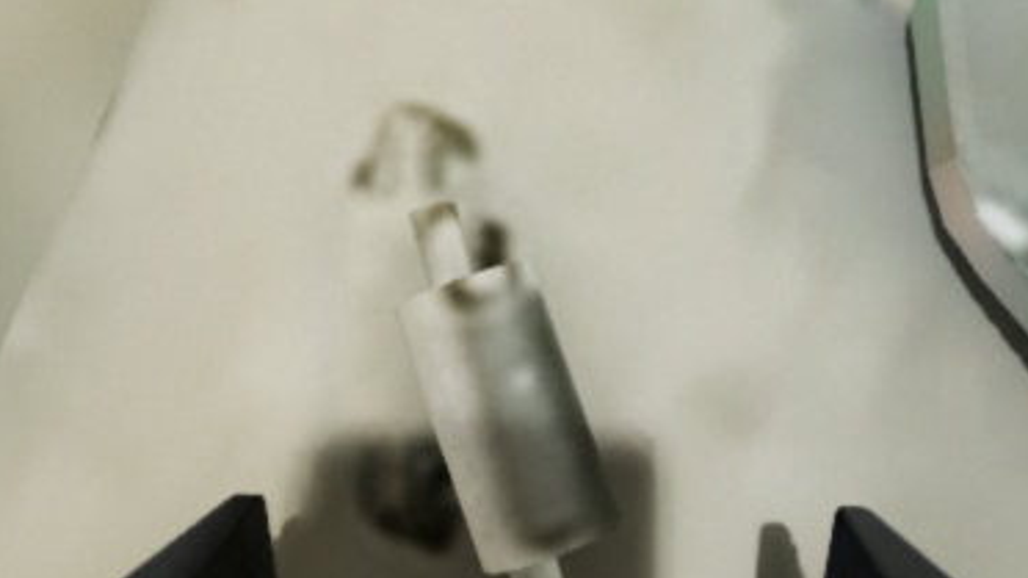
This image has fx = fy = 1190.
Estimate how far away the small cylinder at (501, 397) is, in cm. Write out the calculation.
True span ~ 4.3 cm
Endpoints: (433, 203), (557, 555)
Apparent span = sqrt((557 - 433)**2 + (555 - 203)**2) = 373 px
Depth = focal length * true span / apparent span = 1190 * 4.3 / 373 = 13.7 cm
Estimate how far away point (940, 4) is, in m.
0.139
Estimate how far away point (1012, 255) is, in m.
0.134
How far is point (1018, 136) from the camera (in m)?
0.135
